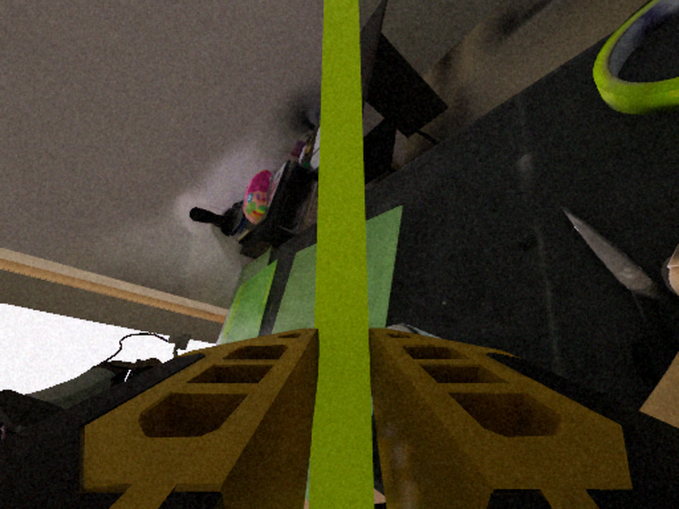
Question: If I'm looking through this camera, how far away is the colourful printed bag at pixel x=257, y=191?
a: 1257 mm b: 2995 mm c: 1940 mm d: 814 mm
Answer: d

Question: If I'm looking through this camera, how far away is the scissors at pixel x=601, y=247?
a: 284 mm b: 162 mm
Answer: b

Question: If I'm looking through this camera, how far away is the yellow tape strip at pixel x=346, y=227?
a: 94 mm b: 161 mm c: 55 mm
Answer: a

